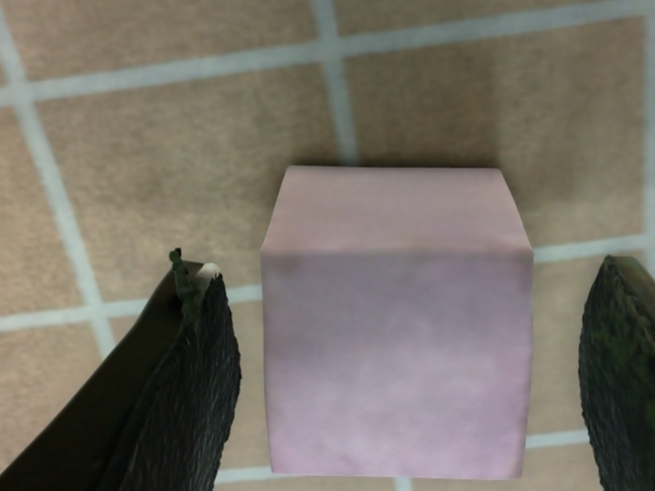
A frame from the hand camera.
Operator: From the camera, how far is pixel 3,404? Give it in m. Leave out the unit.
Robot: 0.151
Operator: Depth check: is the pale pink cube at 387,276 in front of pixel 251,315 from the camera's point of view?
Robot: yes
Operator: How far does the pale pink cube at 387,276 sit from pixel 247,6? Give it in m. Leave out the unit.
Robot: 0.047
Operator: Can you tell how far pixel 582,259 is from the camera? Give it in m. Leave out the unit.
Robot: 0.131
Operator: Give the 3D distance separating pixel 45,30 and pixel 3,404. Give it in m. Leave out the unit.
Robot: 0.071
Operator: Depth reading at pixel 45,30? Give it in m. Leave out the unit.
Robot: 0.119
